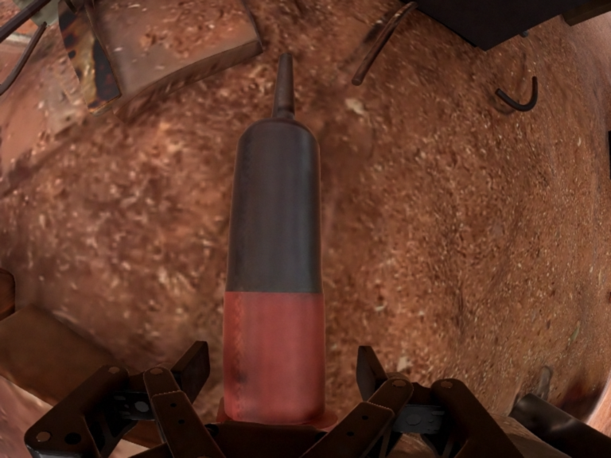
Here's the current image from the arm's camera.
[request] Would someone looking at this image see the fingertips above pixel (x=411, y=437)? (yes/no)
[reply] Yes.
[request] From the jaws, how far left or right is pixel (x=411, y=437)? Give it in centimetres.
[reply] That's 9.8 centimetres right.
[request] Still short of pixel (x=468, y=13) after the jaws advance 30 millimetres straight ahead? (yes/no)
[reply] Yes.
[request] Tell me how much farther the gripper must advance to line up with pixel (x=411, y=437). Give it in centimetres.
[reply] Roughly 2.0 centimetres ahead of the tips.
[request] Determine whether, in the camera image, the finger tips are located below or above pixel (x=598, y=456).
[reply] The finger tips appear above pixel (x=598, y=456) in the camera image.
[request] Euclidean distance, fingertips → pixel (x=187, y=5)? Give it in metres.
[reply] Close to 0.245 metres.
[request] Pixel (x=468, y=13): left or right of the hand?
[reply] My answer: right.
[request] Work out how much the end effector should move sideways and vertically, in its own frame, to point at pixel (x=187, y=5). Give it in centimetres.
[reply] The in-plane displacement from the gripper axis to pixel (x=187, y=5) amounts to 7.4 centimetres left and 23.4 centimetres up.
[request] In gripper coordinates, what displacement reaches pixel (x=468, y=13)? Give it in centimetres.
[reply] The gripper should go 17.8 centimetres right, 28.6 centimetres up and 5.1 centimetres forward.
